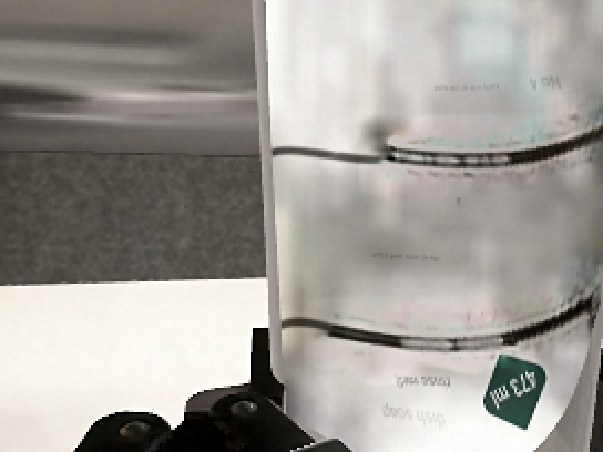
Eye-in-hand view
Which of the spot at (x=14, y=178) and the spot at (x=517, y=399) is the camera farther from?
The spot at (x=14, y=178).
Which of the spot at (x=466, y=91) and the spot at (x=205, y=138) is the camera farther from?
The spot at (x=205, y=138).
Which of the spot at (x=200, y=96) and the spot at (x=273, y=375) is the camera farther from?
The spot at (x=200, y=96).
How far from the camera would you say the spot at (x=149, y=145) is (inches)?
Approx. 20.6 in.
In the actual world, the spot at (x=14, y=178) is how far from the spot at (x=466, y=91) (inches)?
Approx. 18.0 in.
